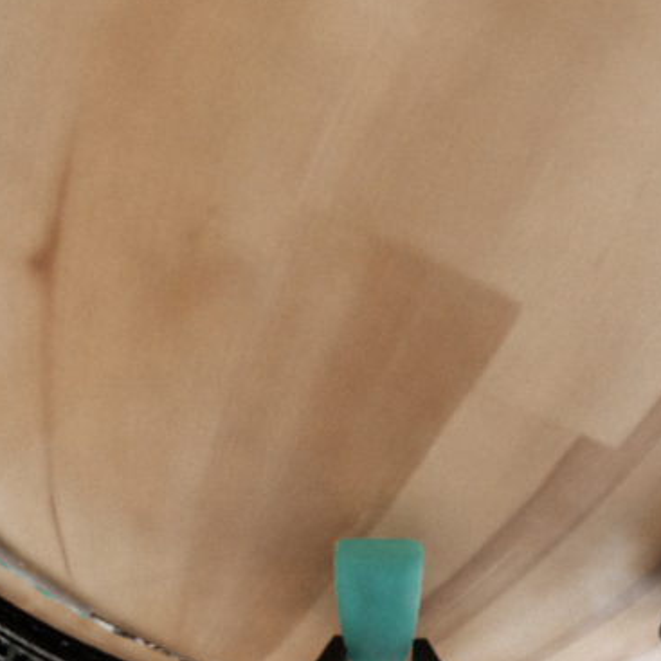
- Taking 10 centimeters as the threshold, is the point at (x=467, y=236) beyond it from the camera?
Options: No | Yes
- No
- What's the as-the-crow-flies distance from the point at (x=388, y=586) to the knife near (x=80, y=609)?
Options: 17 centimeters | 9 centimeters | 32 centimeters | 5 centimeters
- 17 centimeters
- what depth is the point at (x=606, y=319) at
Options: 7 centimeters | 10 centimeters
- 7 centimeters
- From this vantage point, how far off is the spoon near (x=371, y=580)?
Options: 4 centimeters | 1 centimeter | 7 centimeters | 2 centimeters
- 7 centimeters
